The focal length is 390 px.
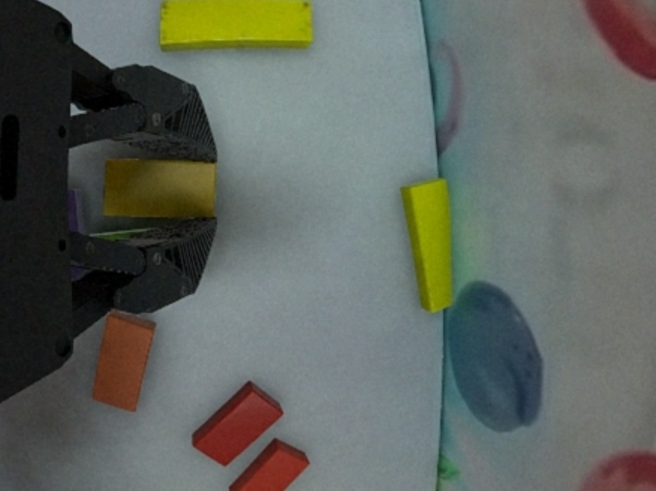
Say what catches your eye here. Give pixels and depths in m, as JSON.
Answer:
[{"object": "long yellow block", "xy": [234, 24], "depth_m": 0.194}, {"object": "dark red short block", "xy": [231, 428], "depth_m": 0.229}, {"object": "orange short block", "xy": [119, 351], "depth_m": 0.200}, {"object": "pale yellow short block", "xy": [168, 186], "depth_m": 0.187}, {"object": "light red block", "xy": [280, 466], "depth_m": 0.245}]

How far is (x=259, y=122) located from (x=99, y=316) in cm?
15.5

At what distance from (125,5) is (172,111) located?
126 millimetres

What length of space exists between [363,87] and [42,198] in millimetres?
216

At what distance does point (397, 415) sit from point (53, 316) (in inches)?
10.86

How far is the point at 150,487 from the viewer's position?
232mm

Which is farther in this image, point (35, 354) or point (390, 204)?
point (390, 204)

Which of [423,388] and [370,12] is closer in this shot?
[370,12]

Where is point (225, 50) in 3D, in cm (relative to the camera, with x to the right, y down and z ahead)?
(-6.3, -11.8, 20.9)

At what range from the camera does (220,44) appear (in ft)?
0.652

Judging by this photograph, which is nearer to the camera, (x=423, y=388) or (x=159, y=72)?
(x=159, y=72)

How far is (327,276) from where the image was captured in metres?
0.251

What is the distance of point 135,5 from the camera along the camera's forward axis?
0.186 metres

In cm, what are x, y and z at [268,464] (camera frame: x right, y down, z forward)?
(-4.2, 15.5, 24.2)

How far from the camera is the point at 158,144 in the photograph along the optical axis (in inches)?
6.06

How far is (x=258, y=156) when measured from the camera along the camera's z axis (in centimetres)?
22.6

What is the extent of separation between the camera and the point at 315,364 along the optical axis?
25.8cm

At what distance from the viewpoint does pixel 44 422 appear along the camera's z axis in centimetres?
20.1
